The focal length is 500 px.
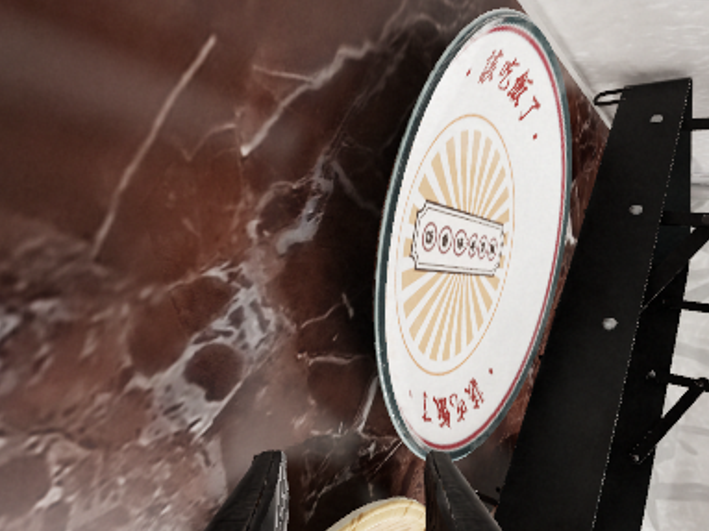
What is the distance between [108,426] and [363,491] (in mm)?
130

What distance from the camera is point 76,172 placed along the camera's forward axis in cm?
10.4

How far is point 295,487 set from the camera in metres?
0.177

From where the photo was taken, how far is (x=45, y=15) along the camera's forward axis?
9.6 centimetres

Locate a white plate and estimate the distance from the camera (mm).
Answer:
[504, 130], 254 mm

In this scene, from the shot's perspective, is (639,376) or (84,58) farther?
(639,376)

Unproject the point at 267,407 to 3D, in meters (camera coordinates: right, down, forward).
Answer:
(-0.028, 0.046, 0.159)

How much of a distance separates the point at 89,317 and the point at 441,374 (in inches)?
6.70

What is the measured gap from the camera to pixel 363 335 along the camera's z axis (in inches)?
7.69

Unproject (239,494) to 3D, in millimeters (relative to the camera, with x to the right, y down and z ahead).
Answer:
(-19, 38, 80)

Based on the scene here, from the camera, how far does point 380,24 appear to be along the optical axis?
0.570ft

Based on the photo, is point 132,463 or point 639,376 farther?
point 639,376

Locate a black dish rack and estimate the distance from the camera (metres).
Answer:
[606, 426], 0.279 metres

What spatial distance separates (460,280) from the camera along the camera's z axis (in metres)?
0.242

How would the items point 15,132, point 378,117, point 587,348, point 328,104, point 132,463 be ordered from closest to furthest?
point 15,132
point 132,463
point 328,104
point 378,117
point 587,348

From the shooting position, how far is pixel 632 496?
0.485m

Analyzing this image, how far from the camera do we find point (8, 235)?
0.096 m

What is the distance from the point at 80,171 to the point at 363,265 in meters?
0.105

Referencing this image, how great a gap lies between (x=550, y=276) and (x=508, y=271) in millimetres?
36
